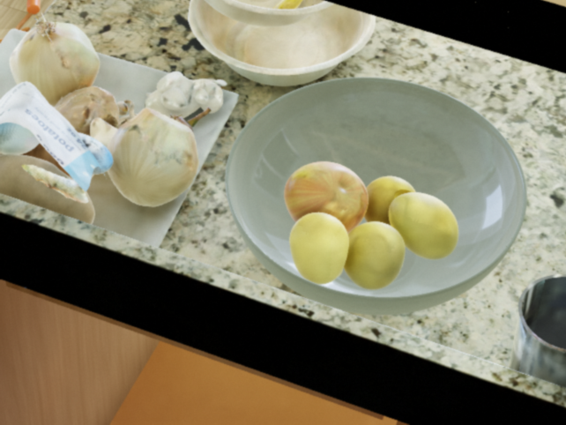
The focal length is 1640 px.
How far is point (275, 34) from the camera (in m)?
1.871
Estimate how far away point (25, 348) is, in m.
2.024
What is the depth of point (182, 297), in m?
1.515
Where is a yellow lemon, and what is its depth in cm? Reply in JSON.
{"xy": [428, 230], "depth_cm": 159.1}
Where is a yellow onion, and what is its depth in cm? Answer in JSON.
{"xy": [157, 157], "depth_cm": 160.8}
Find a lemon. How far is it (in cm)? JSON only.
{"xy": [380, 270], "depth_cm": 158.0}
